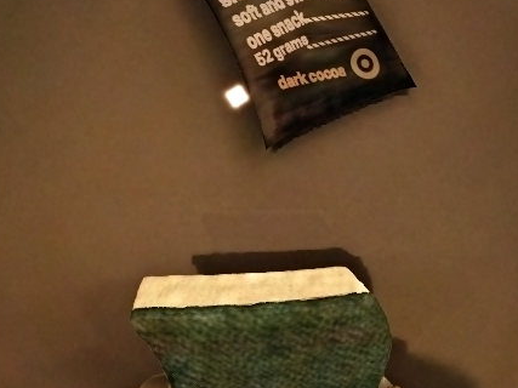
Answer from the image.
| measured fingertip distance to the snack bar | 0.137 meters |
